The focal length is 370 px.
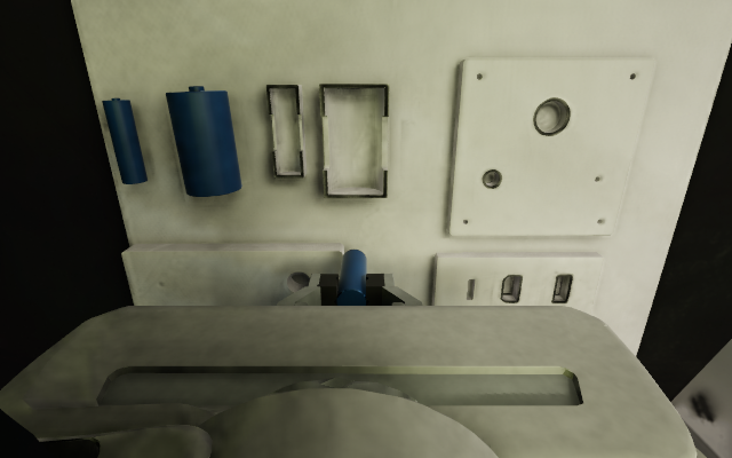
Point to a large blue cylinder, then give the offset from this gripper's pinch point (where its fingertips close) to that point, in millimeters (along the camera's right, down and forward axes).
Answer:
[206, 140], offset (-82, -80, 2)

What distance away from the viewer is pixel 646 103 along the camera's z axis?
0.760ft

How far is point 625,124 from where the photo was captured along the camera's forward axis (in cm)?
22.7

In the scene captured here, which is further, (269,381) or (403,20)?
(403,20)

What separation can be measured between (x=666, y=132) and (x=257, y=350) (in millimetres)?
274

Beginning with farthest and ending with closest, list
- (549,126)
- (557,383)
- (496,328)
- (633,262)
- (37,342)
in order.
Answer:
1. (37,342)
2. (633,262)
3. (549,126)
4. (496,328)
5. (557,383)

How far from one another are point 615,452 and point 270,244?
0.22 meters

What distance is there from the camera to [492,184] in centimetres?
24.3

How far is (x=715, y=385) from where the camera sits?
0.70 meters

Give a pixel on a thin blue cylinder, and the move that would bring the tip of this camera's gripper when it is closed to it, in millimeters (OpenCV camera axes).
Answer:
(127, 133), offset (-137, -88, 19)

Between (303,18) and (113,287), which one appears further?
(113,287)

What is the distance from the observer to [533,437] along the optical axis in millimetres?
93

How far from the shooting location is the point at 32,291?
28.4 cm

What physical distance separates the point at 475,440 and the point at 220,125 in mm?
199

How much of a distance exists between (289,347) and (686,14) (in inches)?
11.09

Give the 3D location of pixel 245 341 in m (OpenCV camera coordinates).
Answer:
(-0.042, 0.039, 0.130)

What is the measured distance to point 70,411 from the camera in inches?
3.55

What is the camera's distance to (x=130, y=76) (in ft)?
0.74

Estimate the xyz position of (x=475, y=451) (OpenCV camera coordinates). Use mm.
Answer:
(21, 44, 73)
